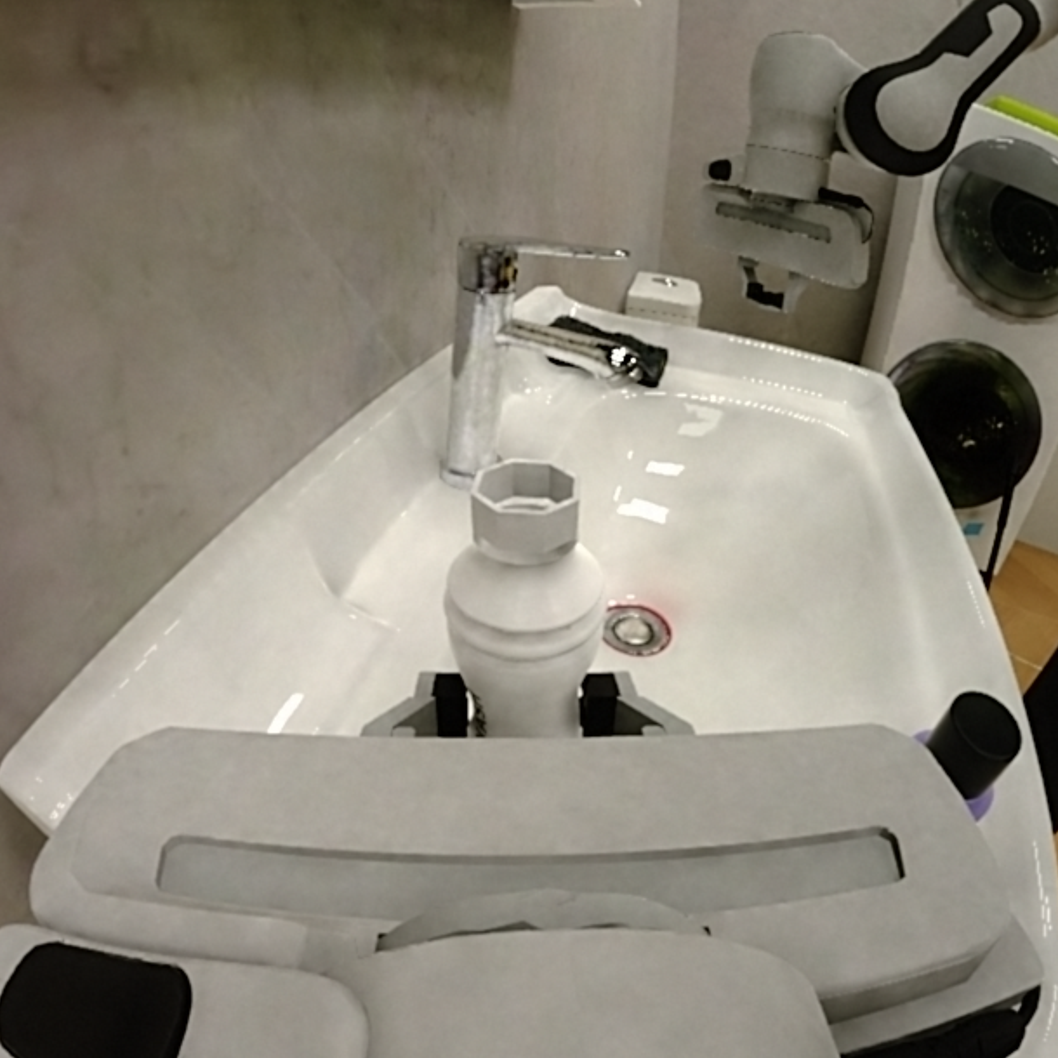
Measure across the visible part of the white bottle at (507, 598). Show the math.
Actual size ≈ 4.0 cm
Edges: (443, 598), (605, 598)
Apparent size = 605 - 443 = 162 px
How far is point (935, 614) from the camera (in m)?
0.368
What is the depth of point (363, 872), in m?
0.104
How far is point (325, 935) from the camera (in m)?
0.081
